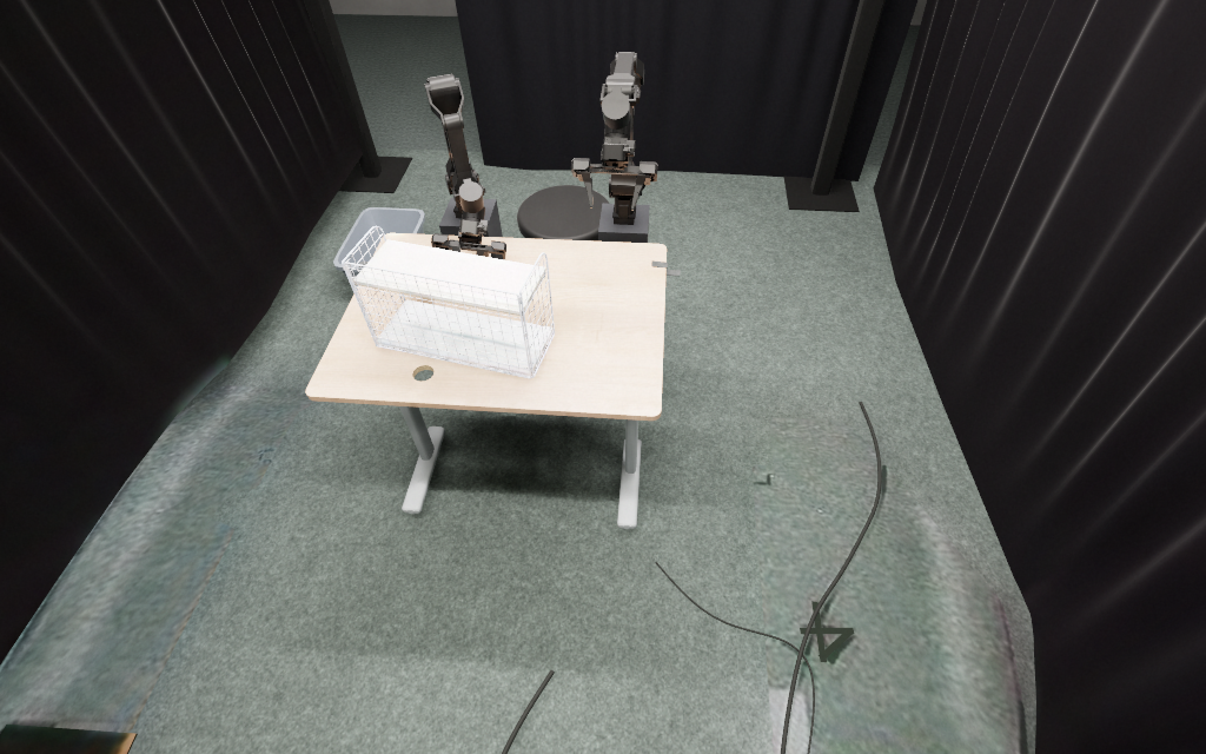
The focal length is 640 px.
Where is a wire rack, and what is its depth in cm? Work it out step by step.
Location: (468, 349)
Endpoints: (438, 359), (455, 251)
Span in the image = √((455 - 438)² + (359 - 251)²) = 109 px
Real span ≈ 25.2 cm
Depth = focal length × real span / span in the image = 640 × 25.2 / 109 = 148.0 cm
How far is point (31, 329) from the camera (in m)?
1.578
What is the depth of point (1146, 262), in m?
1.320
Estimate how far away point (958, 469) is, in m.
2.038
